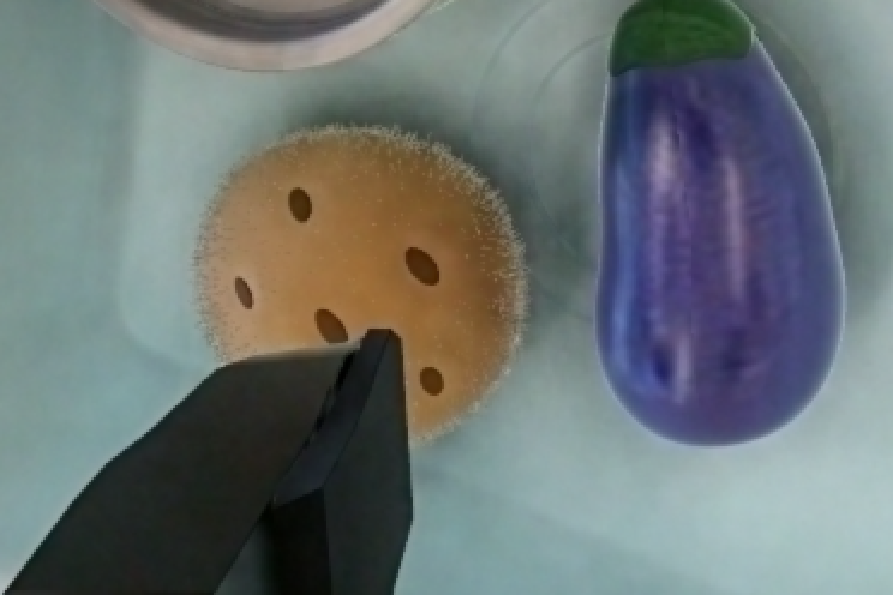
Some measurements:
> Which way is the orange-brown cookie, left or right of the gripper jaws?
Left
> the depth at the purple eggplant, in centimeters?
18.7cm
> What left/right and up/down correction puts the purple eggplant dead ahead of the jaws, in centimeters?
Right by 0.8cm, up by 0.2cm
